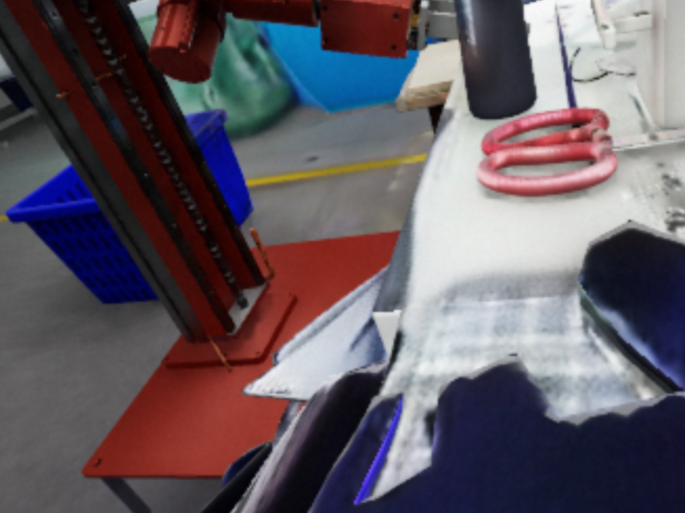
Input: What's the difference between how far the dark thread cones @ (493, 15) is and how far point (663, 405) is from the camera? Reply in plain English.
Output: How much farther the dark thread cones @ (493, 15) is than point (663, 405) from the camera: 21.2 centimetres.
Input: Which one is less deep in the scene, the dark fabric offcut @ (642, 277) or point (70, 350)? Reply in plain English.
Output: When the dark fabric offcut @ (642, 277) and point (70, 350) are compared by distance to the camera, the closer is the dark fabric offcut @ (642, 277).
Input: Is point (600, 97) in front of the red handled scissors @ (572, 143), as seen from the camera? True or false?
Output: False.
Input: In this picture, how far from the camera is point (355, 455)? Reply in plain English.
Output: Measured from the camera, point (355, 455) is 17.6 centimetres away.
Input: What depth would a depth sensor at the camera report for point (390, 174)? Reply in plain English.
Output: The camera depth at point (390, 174) is 203.7 centimetres.
Input: Measure how far the dark fabric offcut @ (642, 277) and the red handled scissors @ (572, 143) are from each other. Reply in plain English.
Output: The actual distance between the dark fabric offcut @ (642, 277) and the red handled scissors @ (572, 143) is close to 13.6 centimetres.
